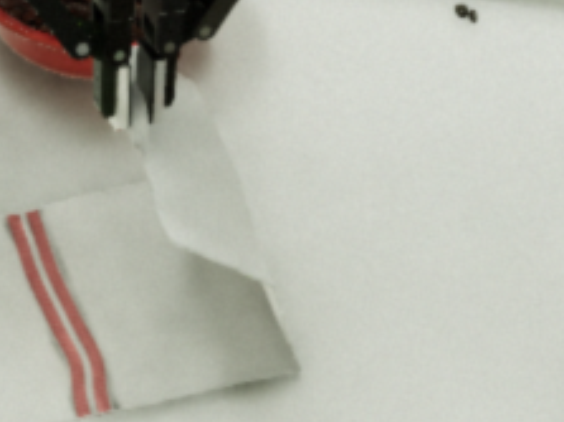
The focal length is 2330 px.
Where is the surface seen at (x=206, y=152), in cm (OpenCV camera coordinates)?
(-3.7, -2.9, 114.7)

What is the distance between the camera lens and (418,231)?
125.5 cm

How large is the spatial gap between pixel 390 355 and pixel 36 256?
0.189m

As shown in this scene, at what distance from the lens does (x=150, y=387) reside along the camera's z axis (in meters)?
1.150

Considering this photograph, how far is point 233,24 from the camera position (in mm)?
1347

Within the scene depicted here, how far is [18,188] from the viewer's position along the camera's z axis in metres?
1.234

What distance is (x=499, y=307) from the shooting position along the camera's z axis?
1226 mm

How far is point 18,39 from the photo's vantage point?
4.143 ft

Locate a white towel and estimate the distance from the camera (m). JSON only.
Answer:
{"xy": [145, 324], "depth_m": 1.178}

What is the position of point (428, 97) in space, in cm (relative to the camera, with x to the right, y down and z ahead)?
(8.3, -6.4, 132.7)

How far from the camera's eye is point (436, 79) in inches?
52.69

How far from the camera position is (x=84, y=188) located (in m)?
1.241

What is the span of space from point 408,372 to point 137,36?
0.255 metres
